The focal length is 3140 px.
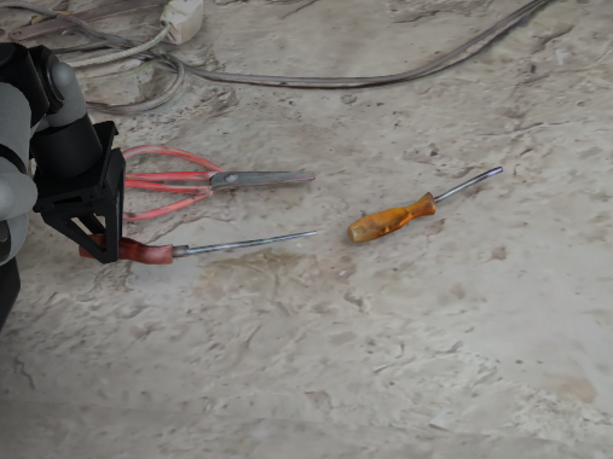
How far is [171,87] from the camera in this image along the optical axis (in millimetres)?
2971

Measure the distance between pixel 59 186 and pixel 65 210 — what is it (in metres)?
0.028

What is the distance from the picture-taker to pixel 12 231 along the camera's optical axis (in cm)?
232.3

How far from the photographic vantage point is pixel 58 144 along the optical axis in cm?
262.9

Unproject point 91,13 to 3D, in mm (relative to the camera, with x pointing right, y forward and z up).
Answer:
(-212, 3091, 213)

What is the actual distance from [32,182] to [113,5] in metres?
0.788

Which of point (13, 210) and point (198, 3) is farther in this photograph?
point (198, 3)

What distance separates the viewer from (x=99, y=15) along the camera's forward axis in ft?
10.130

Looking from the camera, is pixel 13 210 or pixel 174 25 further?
pixel 174 25

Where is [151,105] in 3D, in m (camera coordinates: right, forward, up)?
(-0.146, 2.960, 0.117)

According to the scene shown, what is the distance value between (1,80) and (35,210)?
0.176 metres

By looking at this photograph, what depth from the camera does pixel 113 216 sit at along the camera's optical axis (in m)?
2.665

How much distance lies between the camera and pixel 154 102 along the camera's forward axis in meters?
2.960

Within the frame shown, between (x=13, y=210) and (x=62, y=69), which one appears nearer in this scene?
(x=13, y=210)

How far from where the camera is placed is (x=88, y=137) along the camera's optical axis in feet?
8.675

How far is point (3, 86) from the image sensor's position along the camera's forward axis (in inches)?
97.84

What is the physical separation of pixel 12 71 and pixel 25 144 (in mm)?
94
